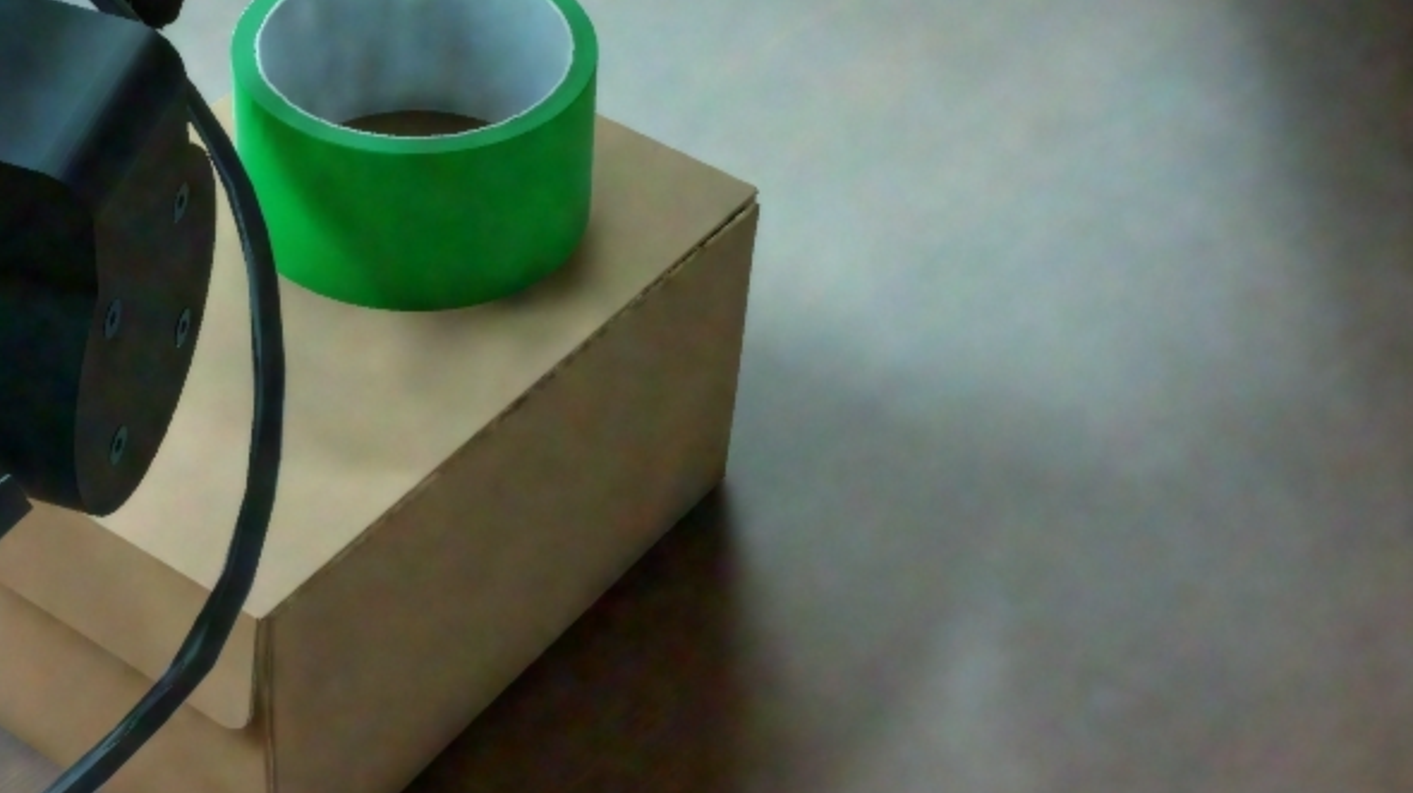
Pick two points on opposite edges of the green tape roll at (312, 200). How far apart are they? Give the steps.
Physical size ~ 8.7 cm
Opposite edges: (234, 128), (593, 128)
Apparent size = 593 - 234 = 359 px
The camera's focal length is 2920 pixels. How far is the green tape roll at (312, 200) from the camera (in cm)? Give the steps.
Depth = focal length * physical size / apparent size = 2920 * 8.7 / 359 = 70.8 cm
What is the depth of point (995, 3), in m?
1.002
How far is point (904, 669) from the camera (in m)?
0.755
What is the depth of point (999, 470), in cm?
81.5
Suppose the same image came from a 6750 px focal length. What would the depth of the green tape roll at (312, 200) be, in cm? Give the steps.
Depth = focal length * physical size / apparent size = 6750 * 8.7 / 359 = 163.6 cm
